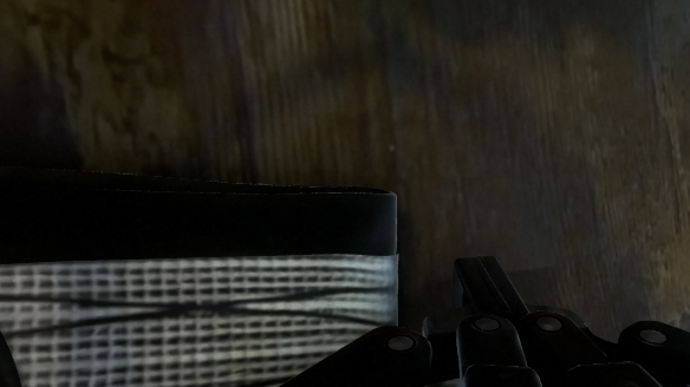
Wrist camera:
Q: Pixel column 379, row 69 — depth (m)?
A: 0.175m
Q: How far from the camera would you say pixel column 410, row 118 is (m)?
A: 0.180m
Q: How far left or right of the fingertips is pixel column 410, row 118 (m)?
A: left by 0.016m
